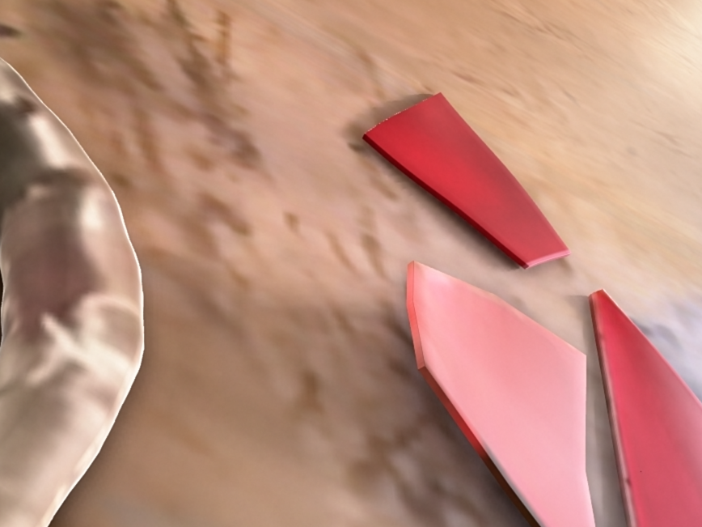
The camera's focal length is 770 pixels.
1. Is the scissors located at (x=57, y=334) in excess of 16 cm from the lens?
Nope.
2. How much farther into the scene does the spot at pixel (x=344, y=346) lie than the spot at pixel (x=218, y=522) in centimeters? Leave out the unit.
3.1
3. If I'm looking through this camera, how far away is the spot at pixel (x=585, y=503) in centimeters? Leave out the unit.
13.5
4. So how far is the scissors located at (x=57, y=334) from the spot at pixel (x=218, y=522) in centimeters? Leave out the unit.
3.3
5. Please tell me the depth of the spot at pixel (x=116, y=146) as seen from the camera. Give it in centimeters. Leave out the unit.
12.8
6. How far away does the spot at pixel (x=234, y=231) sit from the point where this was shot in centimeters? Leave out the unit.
13.1
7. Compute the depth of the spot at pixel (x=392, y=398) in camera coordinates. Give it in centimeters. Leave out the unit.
12.8
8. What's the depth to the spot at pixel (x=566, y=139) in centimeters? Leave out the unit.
23.0
